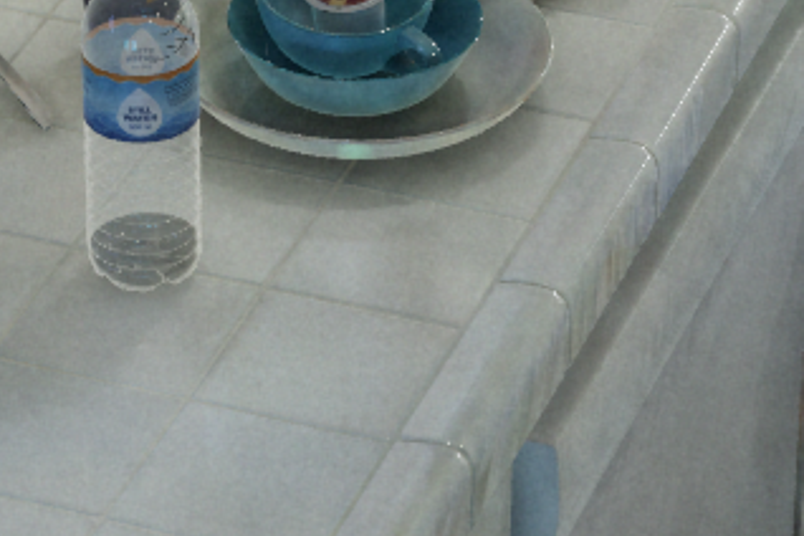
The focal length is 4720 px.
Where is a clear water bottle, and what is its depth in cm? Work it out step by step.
Location: (145, 178)
Edges: (83, 115), (199, 114)
Size in the image = √((199 − 83)² + (115 − 114)²) = 116 px
True size ≈ 6.0 cm
Depth = focal length × true size / size in the image = 4720 × 6.0 / 116 = 244.1 cm
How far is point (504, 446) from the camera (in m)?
2.434
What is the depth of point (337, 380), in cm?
243.7
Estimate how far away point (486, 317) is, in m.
2.484
